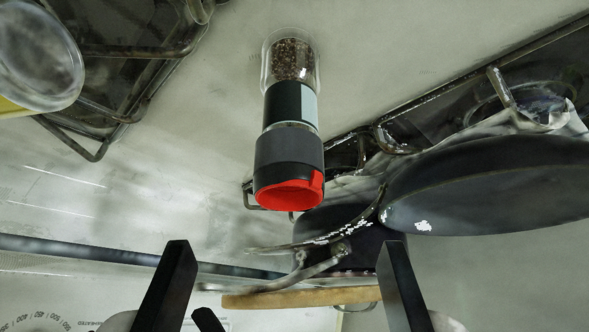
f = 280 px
The estimated distance from the round wooden board at column 328, row 295 to the frying pan at column 482, row 177 is 21 centimeters.
The frying pan at column 482, row 177 is at a depth of 30 centimeters.
In the real scene, pixel column 440, row 111 and the pepper grinder at column 299, row 180 are separated by 24 centimeters, point to point.
